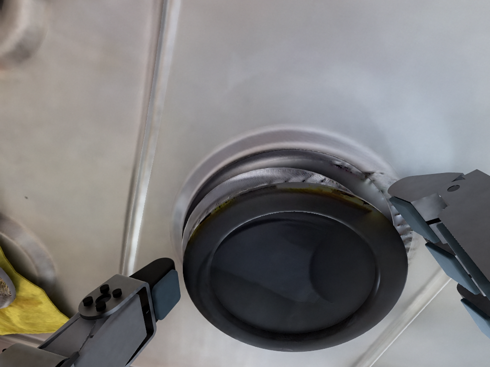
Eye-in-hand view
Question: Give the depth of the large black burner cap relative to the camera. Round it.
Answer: about 14 centimetres

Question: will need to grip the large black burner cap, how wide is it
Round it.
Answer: about 13 centimetres

